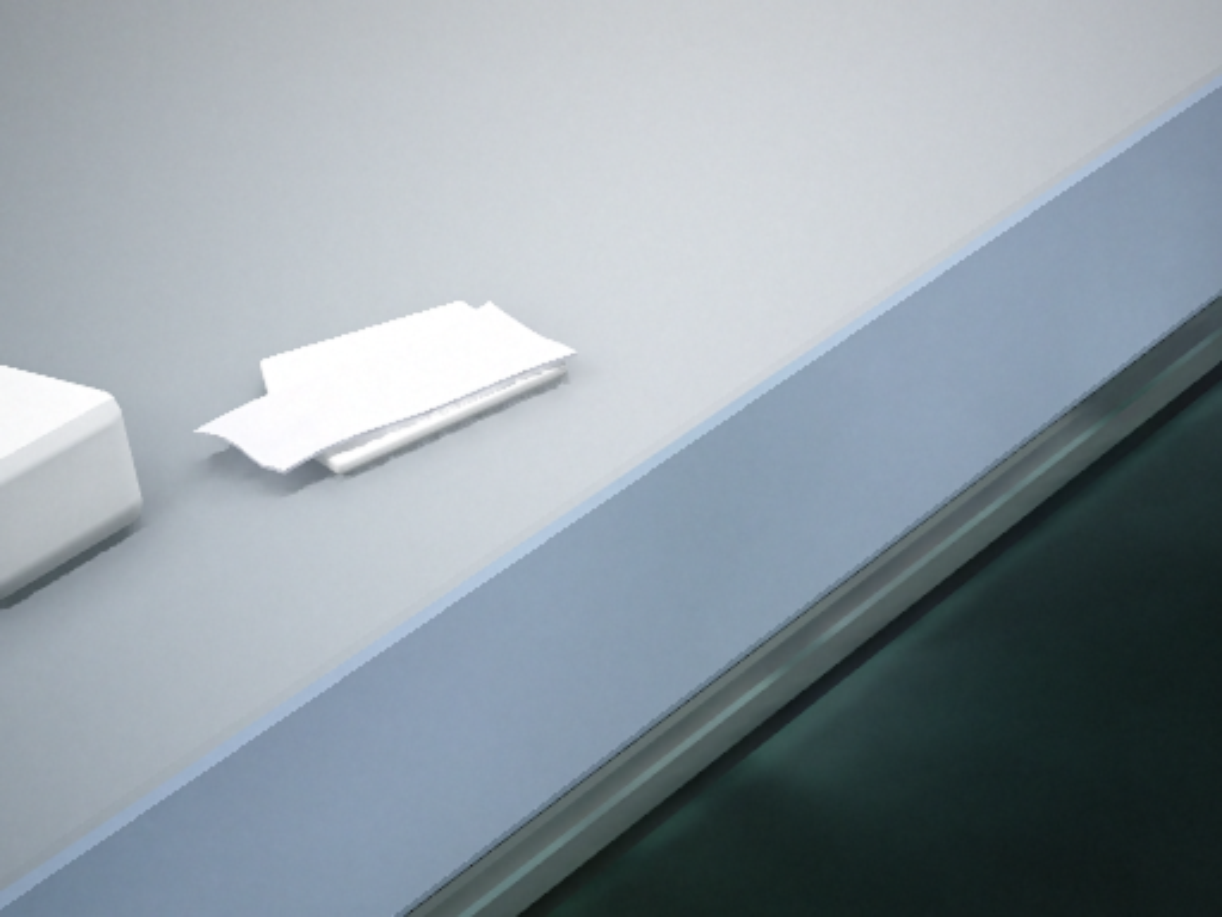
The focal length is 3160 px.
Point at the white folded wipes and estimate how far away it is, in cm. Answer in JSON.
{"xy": [421, 385], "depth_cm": 45.1}
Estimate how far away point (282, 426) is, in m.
0.442
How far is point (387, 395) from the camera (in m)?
0.449
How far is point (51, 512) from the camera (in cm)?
41.7
